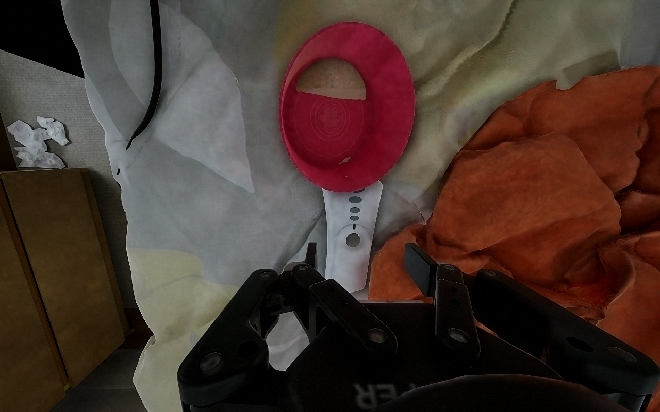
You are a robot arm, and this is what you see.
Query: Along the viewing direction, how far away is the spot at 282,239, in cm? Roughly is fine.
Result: 23 centimetres
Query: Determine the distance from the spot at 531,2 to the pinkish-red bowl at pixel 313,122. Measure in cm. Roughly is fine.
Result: 22 centimetres
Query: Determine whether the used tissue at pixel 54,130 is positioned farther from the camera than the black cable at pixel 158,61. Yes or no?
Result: yes
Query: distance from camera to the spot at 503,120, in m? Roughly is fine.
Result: 0.19 metres
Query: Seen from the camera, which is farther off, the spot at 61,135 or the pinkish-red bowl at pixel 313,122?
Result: the spot at 61,135
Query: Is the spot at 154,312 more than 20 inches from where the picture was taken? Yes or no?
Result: no
